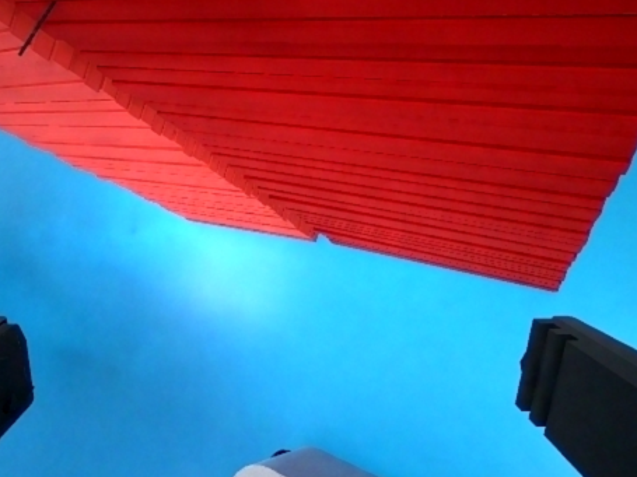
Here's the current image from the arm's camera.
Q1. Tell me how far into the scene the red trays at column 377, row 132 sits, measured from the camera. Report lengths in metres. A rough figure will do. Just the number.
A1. 0.48

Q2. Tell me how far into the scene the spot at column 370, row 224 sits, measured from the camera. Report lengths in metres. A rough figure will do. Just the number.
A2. 0.89

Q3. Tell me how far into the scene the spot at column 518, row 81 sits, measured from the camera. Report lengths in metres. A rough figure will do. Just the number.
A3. 0.34

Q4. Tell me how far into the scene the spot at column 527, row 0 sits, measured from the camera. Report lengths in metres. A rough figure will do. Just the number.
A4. 0.27

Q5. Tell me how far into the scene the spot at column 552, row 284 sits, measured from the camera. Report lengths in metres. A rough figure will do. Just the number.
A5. 0.92

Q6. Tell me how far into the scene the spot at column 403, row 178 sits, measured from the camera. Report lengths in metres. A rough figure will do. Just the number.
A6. 0.58

